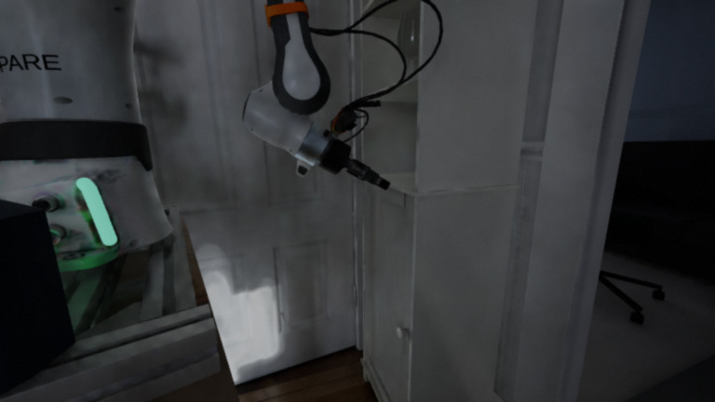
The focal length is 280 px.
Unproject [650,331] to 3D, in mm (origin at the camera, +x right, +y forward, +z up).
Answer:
(1489, 1430, -665)

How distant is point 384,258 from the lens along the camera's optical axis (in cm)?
86.7

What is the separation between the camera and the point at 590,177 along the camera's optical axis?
1.892 feet

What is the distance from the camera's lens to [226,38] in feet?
2.89

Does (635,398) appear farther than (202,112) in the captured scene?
Yes

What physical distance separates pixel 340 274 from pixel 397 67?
82.6cm

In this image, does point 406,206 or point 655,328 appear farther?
point 655,328

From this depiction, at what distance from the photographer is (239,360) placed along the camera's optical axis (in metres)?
1.09

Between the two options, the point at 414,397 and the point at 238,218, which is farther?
the point at 238,218

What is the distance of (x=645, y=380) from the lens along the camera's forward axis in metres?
1.15

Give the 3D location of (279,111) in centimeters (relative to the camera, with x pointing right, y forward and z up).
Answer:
(-15.5, 55.9, 17.9)

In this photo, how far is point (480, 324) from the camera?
784mm

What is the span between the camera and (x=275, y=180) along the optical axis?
1.03m

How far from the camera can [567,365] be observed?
0.68m

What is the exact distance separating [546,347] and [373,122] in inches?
31.09

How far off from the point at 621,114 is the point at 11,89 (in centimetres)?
91.3

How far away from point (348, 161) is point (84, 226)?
433mm
